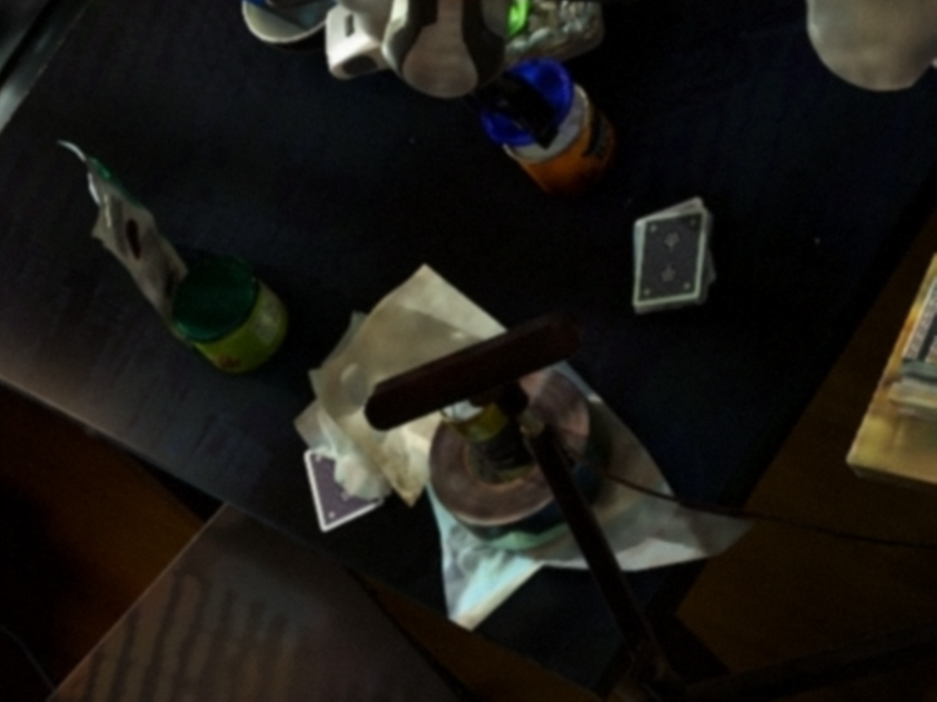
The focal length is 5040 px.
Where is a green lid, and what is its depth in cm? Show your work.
Pixel: (210, 300)
Endpoints: (179, 334), (249, 264)
Span in the image = √((249 − 179)² + (334 − 264)²) = 99 px
True span ≈ 8.8 cm
Depth = focal length × true span / span in the image = 5040 × 8.8 / 99 = 448.0 cm
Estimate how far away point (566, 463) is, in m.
3.781
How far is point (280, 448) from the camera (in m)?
4.491
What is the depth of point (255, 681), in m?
4.741
